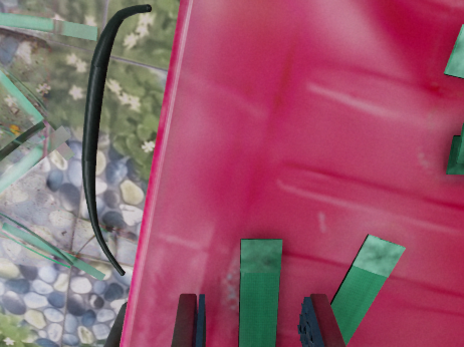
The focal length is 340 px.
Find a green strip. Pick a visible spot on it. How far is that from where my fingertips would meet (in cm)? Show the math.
Where the fingertips would meet: at (252, 313), depth ≈ 12.5 cm
Green strip: at (254, 258), depth ≈ 12.8 cm
Forward = object depth − fingertip depth = 12.8 − 12.5 = 0.3 cm
Right of the fingertips ≈ 0.1 cm
Down from the fingertips ≈ -1.9 cm
Distance = √(forward² + right² + down²) = √(0.3² + 0.1² + (-1.9)²) = 1.9 cm
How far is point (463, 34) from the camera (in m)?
0.108
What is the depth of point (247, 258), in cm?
12.9
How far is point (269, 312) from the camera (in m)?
0.136
